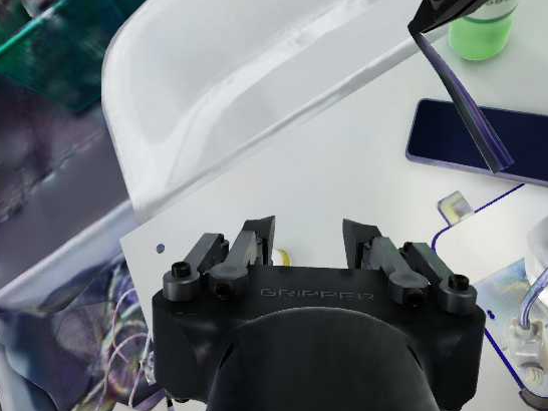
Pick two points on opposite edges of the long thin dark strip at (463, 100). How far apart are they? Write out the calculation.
Physical size ≈ 9.1 cm
Endpoints: (431, 45), (503, 168)
Apparent size = √((503 − 431)² + (168 − 45)²) = 143 px
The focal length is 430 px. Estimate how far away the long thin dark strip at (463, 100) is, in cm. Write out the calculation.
Distance from the camera = focal length × physical size ÷ apparent size = 430 × 9.1 ÷ 143 = 27.4 cm
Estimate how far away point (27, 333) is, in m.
0.896
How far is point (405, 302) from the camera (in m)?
0.117
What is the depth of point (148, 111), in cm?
70.5
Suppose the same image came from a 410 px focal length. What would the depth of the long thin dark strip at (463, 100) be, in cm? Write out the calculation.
Distance from the camera = focal length × physical size ÷ apparent size = 410 × 9.1 ÷ 143 = 26.1 cm
